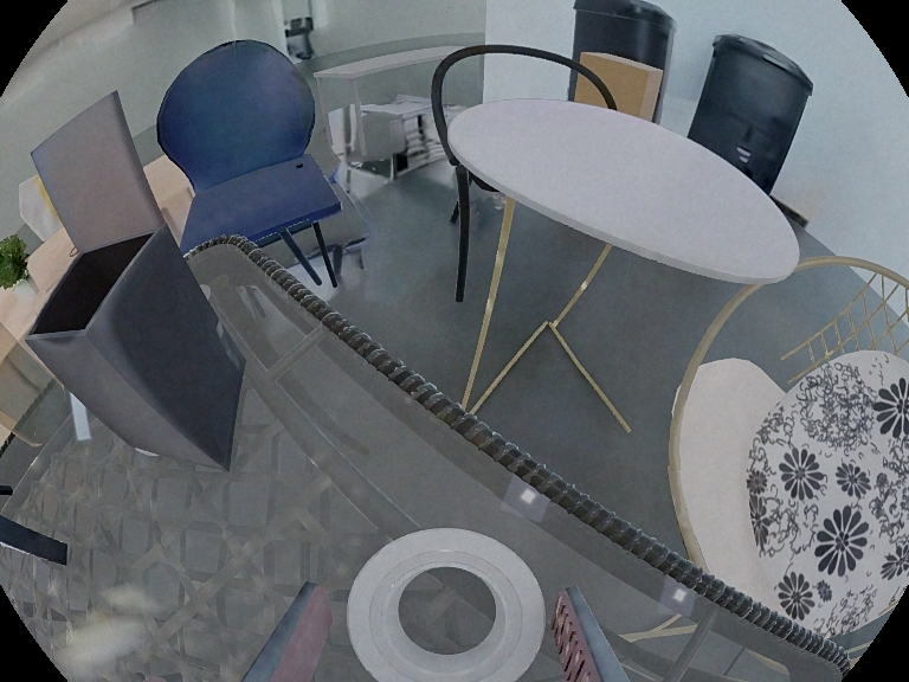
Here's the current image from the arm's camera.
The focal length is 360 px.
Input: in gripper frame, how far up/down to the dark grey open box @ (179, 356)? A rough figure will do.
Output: up by 3 inches
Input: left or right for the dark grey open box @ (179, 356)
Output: left
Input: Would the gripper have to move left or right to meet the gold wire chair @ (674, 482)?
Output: right
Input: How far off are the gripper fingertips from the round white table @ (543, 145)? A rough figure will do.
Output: 17 inches
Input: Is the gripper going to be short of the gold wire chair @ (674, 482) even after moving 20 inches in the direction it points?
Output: no
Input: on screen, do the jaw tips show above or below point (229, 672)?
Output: above
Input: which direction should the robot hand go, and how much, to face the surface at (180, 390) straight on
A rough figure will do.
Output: left by 4 inches; up by 3 inches
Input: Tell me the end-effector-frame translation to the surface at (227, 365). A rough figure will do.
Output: left by 5 inches; up by 3 inches; forward by 2 inches
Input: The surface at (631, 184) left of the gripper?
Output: no
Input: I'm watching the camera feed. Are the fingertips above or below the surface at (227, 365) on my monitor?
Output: below
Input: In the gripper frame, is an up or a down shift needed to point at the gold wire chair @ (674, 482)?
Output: down
